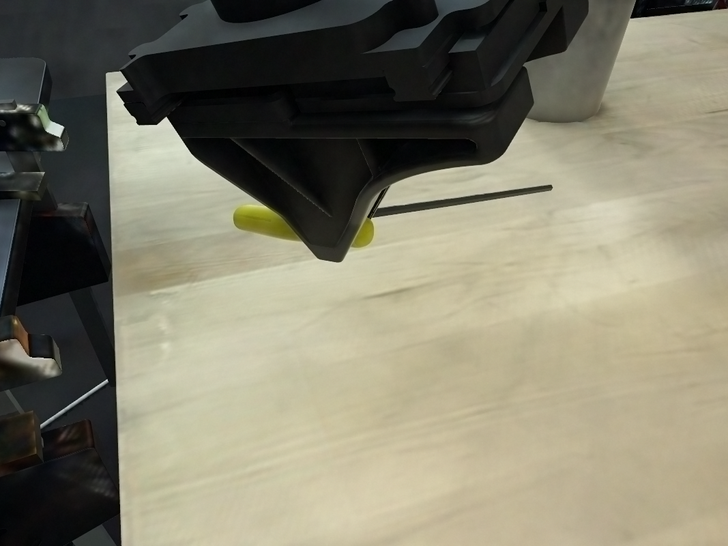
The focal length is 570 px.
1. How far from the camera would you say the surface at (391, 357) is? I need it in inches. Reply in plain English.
12.1 inches, roughly.
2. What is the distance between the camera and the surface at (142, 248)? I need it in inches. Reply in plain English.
It's about 14.4 inches away.
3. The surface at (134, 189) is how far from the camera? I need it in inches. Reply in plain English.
About 16.3 inches from the camera.
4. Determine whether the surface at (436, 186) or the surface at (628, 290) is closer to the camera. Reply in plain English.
That would be the surface at (628, 290).
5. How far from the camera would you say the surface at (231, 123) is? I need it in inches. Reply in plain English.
5.8 inches.
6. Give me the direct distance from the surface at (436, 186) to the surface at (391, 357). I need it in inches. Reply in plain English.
Just about 6.6 inches.
